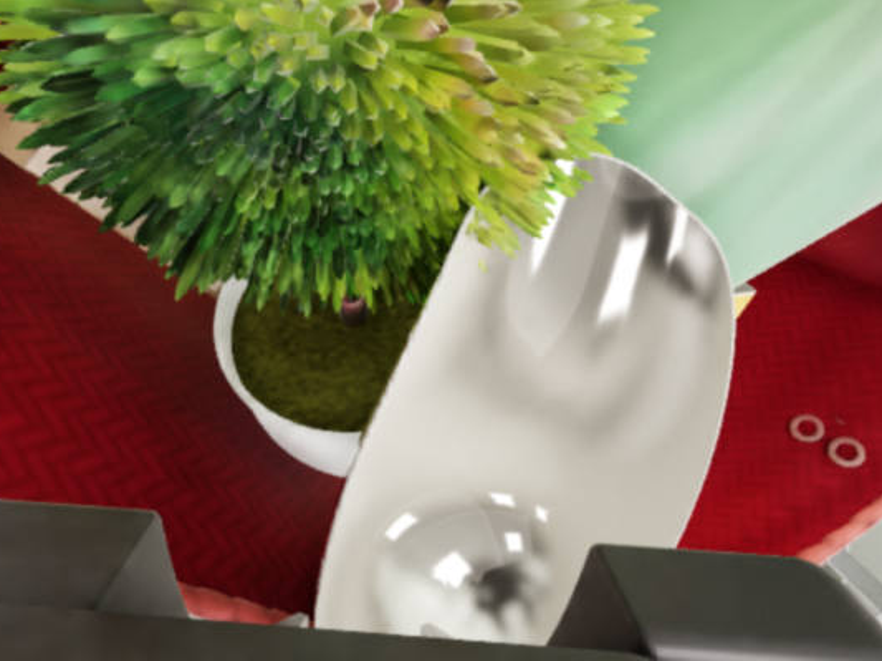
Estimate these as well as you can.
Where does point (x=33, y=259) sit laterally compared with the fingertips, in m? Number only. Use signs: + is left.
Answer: 0.109
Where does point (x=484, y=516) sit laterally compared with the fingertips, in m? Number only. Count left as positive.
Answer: -0.041
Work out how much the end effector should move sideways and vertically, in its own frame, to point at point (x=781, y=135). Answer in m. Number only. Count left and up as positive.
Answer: [-0.086, 0.119]
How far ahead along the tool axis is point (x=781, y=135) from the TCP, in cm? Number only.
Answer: 2.6
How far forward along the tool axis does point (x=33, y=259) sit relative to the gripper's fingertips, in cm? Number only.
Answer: 6.7
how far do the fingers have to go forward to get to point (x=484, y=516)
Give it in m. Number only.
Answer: 0.070
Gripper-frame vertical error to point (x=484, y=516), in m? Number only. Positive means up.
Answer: -0.019
